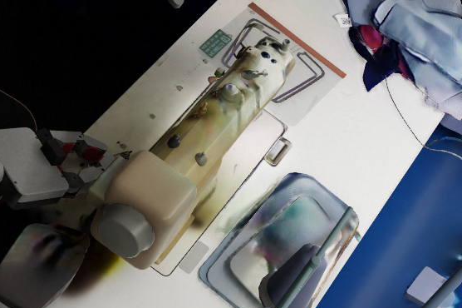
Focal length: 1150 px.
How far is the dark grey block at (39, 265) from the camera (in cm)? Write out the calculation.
Real size ≈ 11.6 cm
Edge pixels: (10, 246), (68, 285)
Size in the image = √((68 - 10)² + (285 - 246)²) = 70 px
Distance = focal length × real size / size in the image = 1150 × 11.6 / 70 = 190.6 cm
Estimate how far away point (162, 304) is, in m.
2.008
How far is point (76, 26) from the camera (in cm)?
334.0
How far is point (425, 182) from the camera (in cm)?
268.4
